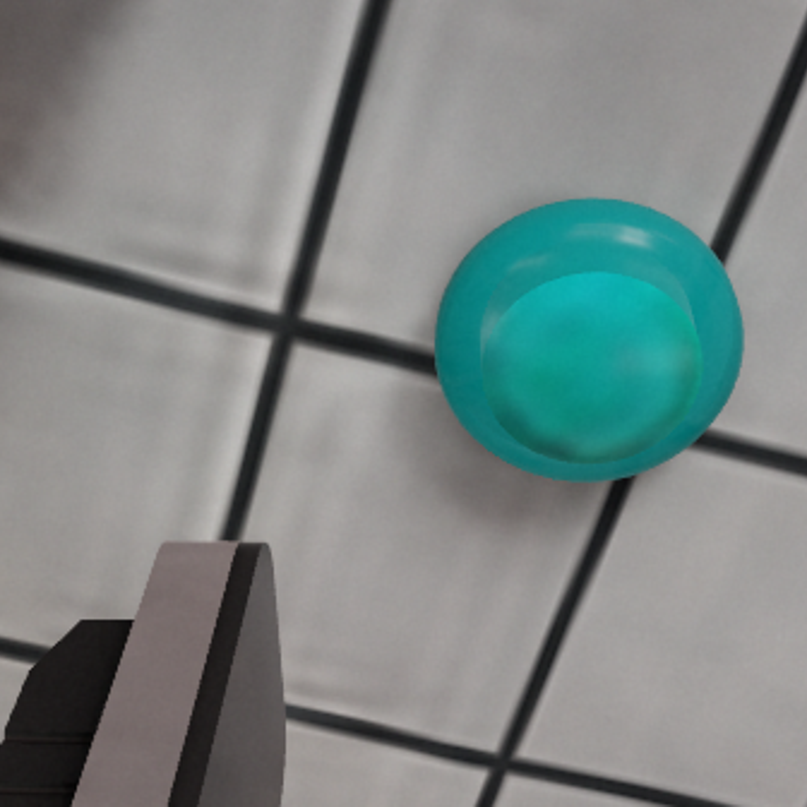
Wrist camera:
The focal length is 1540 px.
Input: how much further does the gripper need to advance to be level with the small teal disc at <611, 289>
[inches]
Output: 1.6 inches forward.
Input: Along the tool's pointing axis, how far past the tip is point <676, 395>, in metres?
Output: Point <676, 395>: 0.041 metres.
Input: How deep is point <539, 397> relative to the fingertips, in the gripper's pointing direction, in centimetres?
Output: 4.0 centimetres from the fingertips.
